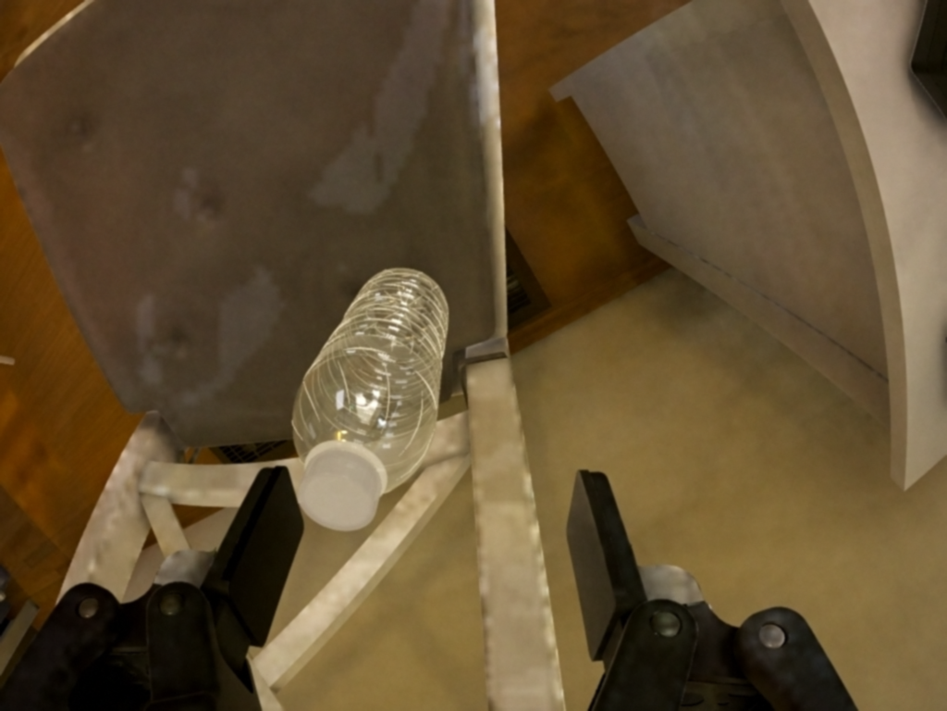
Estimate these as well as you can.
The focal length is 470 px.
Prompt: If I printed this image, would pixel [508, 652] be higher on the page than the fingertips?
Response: No.

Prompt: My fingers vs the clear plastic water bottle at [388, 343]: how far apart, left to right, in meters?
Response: Just about 0.026 m to the left.

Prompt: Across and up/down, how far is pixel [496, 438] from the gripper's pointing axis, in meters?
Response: Move 0.024 m to the right and 0.094 m down.

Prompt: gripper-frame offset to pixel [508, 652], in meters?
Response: In the end effector's own frame, reaching pixel [508, 652] takes a move of 0.026 m to the right, 0.124 m down and 0.020 m forward.

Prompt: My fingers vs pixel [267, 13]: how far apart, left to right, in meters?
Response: Just about 0.123 m to the left.

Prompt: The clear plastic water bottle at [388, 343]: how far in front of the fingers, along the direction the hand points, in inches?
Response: 3.8 in along the approach axis.

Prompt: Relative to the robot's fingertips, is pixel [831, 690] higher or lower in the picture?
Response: In the picture, pixel [831, 690] appears lower than the robot's fingertips.

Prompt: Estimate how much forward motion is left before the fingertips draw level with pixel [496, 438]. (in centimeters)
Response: Around 15.0 cm forward.

